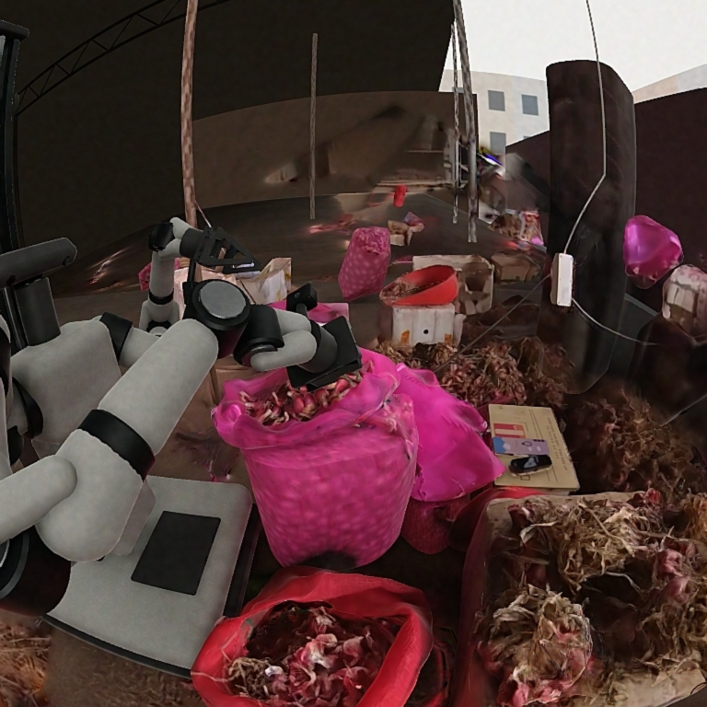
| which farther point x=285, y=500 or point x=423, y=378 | Point x=423, y=378 |
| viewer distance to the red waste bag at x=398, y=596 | 46.6 centimetres |
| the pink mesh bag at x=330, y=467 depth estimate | 54.8 centimetres |
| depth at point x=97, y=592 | 44.6 centimetres |
